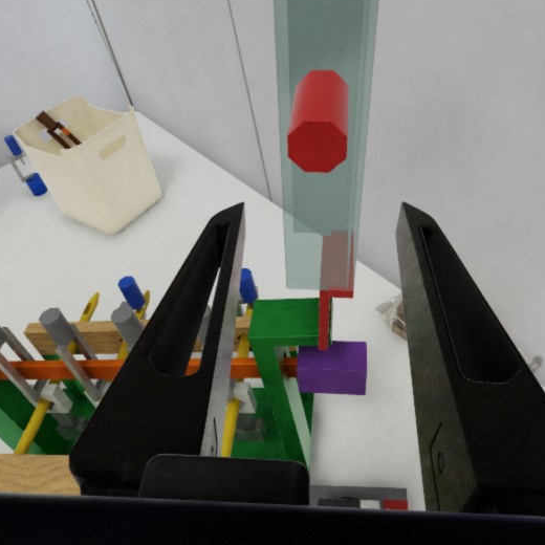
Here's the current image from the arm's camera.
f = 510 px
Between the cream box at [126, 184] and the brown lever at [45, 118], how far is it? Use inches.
Roughly 4.8 inches
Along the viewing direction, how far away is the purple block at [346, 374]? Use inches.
Roughly 11.0 inches
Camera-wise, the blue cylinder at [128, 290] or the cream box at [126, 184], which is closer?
The blue cylinder
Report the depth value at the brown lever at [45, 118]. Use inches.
Roughly 23.8 inches
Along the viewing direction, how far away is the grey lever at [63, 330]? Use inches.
Roughly 11.5 inches
